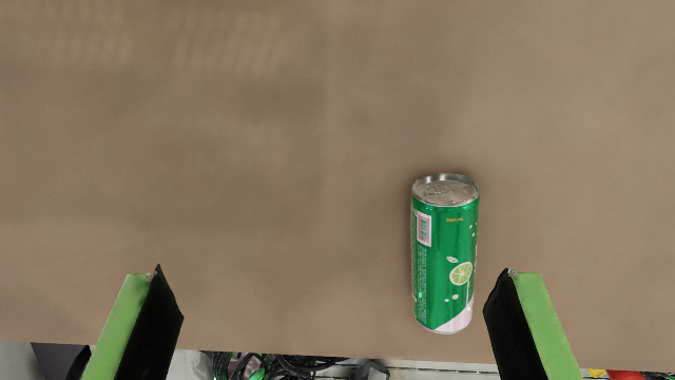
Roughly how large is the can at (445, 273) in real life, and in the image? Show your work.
True span ~ 13.8 cm
Edge pixels: (445, 173), (445, 334)
Apparent span = 334 - 173 = 161 px
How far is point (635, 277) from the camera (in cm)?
37.8
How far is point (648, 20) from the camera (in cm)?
27.5
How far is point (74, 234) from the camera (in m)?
0.357
